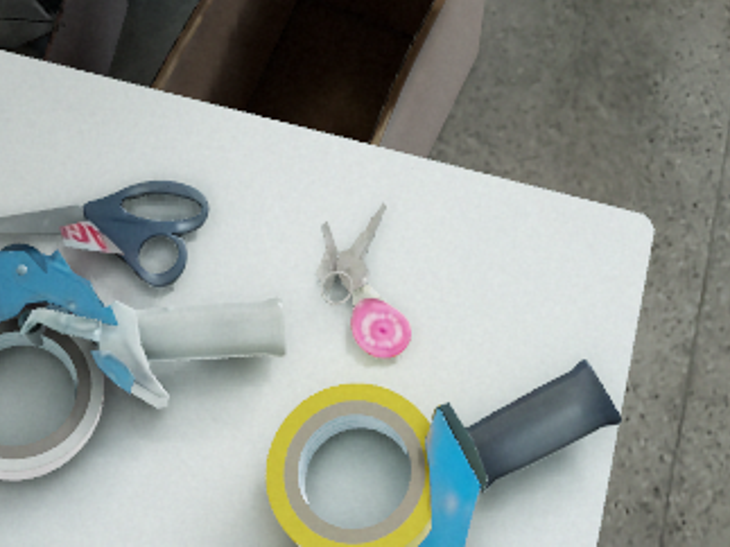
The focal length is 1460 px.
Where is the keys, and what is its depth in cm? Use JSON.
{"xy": [369, 322], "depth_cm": 105.4}
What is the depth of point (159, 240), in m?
1.065
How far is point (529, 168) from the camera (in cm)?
189.3
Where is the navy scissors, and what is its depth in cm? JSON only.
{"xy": [129, 245], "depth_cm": 105.1}
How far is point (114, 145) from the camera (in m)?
1.083
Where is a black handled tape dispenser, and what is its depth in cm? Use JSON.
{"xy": [455, 453], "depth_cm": 98.0}
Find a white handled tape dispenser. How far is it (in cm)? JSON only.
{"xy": [127, 335], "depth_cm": 98.6}
